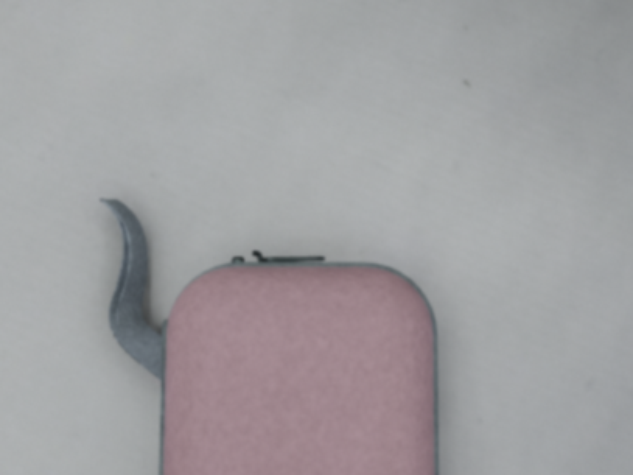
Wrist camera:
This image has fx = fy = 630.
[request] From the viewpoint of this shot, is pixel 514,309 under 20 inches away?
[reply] Yep.
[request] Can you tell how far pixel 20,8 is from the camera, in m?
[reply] Looks like 0.227 meters.
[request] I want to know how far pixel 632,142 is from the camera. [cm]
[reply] 21.0 centimeters from the camera.
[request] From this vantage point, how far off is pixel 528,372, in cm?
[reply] About 19.7 centimeters.
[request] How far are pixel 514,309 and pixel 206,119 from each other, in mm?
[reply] Around 120 millimeters.
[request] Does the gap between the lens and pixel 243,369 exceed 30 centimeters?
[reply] Nope.
